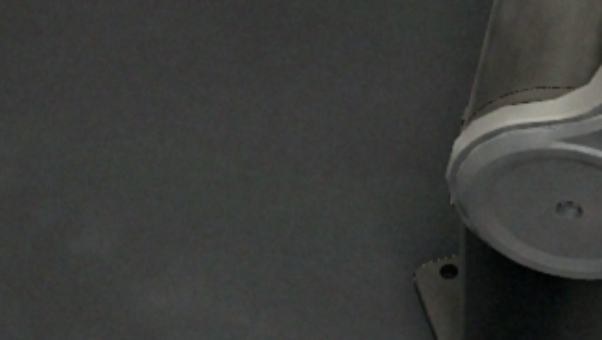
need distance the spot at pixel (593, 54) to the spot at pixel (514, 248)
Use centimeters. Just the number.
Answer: 6
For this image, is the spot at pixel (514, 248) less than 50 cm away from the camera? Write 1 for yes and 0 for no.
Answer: 0
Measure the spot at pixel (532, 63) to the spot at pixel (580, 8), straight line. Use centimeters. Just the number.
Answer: 2
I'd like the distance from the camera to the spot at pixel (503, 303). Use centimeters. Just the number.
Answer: 114
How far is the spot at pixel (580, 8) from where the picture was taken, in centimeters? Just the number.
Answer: 107
